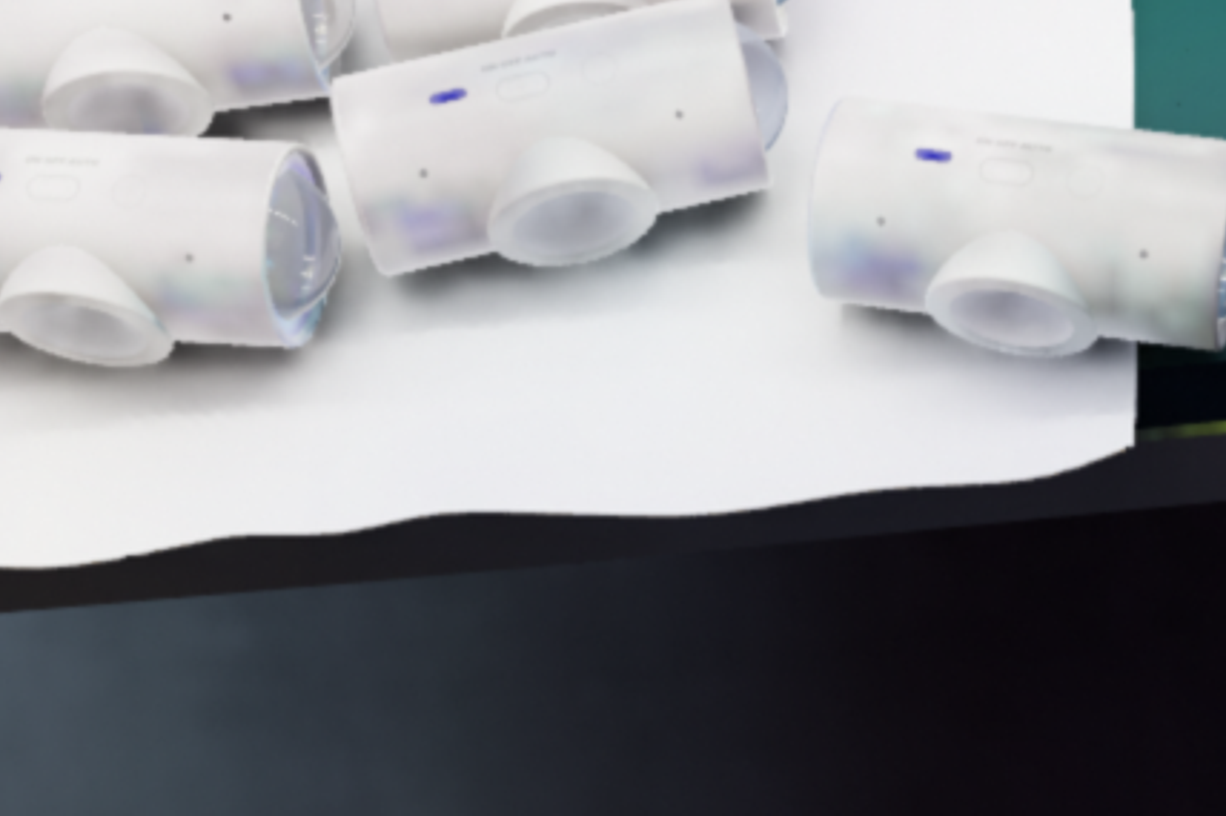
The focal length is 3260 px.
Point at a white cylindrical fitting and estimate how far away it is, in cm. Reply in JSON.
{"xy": [1044, 261], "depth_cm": 73.4}
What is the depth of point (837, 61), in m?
0.818
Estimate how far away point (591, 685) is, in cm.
159.7
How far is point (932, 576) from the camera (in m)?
1.615
